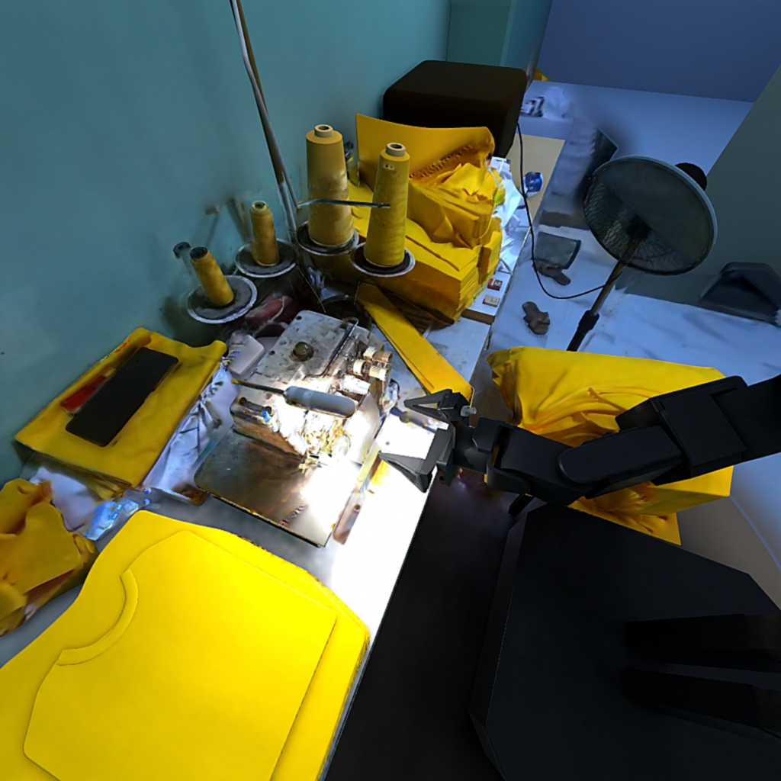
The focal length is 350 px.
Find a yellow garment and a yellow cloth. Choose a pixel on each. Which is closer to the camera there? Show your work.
Yellow garment: pixel (182, 665), depth ≈ 39.7 cm
Yellow cloth: pixel (122, 466), depth ≈ 48.7 cm
Depths: 39.7 < 48.7
Closer: yellow garment
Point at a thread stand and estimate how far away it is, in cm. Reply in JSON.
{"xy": [242, 261], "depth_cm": 68.5}
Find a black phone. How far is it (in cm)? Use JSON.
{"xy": [97, 415], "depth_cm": 51.3}
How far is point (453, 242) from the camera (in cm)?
70.6
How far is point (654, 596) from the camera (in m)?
0.874
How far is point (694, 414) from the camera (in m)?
0.443
